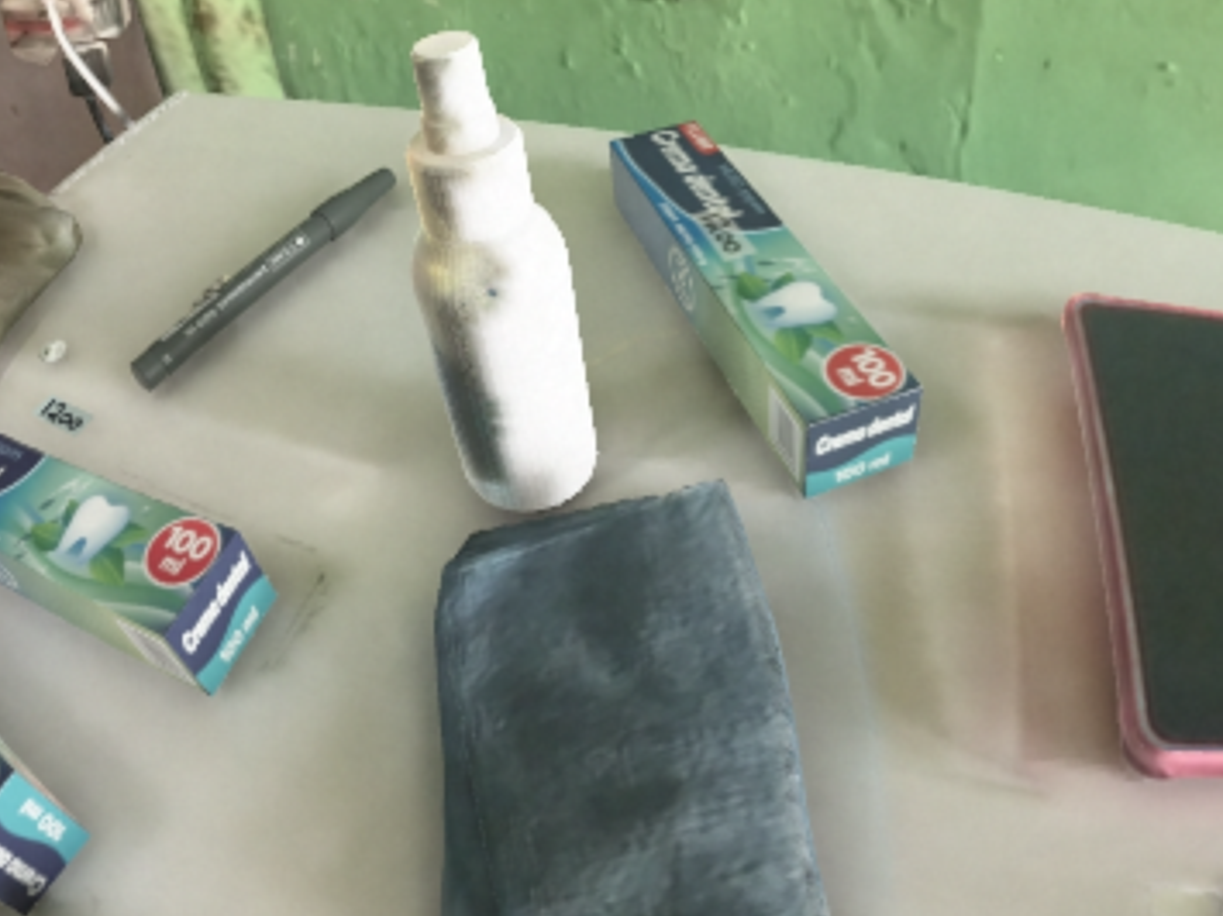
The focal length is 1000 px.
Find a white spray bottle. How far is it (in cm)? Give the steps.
Position in the image: (494, 297)
Edges: (422, 320), (571, 295)
Apparent span = sqrt((571 - 422)^2 + (320 - 295)^2) = 151 px
True span: about 4.0 cm
Distance = focal length * true span / apparent span = 1000 * 4.0 / 151 = 26.5 cm
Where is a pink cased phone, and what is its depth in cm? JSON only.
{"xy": [1166, 445], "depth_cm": 29.9}
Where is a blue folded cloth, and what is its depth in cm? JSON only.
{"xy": [656, 835], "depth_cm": 20.3}
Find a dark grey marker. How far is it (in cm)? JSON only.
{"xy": [232, 301], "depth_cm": 36.6}
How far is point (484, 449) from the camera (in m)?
0.28
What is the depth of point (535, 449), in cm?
28.4
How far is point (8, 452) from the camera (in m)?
0.27
